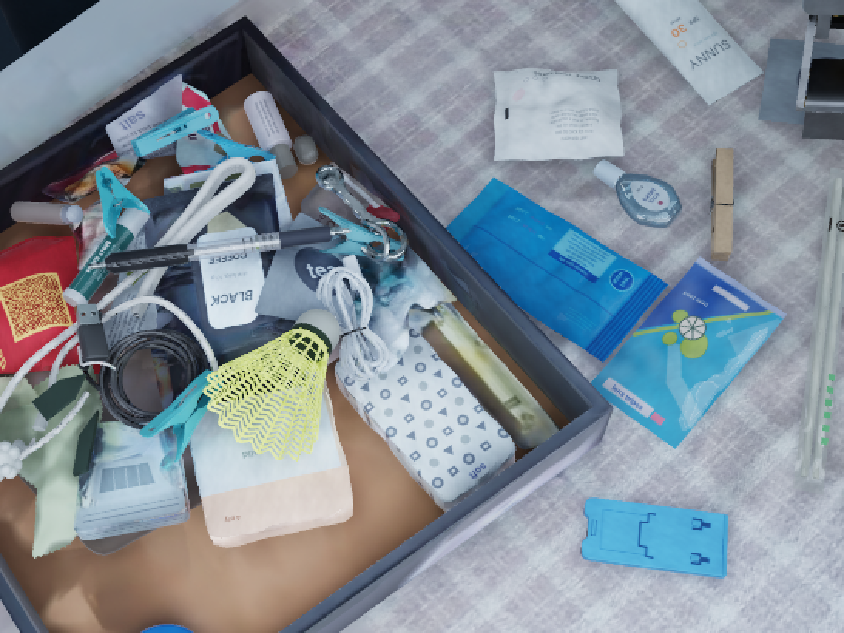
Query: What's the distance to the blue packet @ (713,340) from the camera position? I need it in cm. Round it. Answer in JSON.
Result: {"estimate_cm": 70}
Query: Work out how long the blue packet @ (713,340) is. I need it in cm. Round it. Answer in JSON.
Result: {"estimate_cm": 11}
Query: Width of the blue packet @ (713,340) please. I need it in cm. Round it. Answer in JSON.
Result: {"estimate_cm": 6}
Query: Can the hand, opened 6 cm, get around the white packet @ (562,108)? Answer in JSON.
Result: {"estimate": false}
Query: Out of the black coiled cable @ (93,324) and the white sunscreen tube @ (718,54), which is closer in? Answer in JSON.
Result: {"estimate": "black coiled cable"}
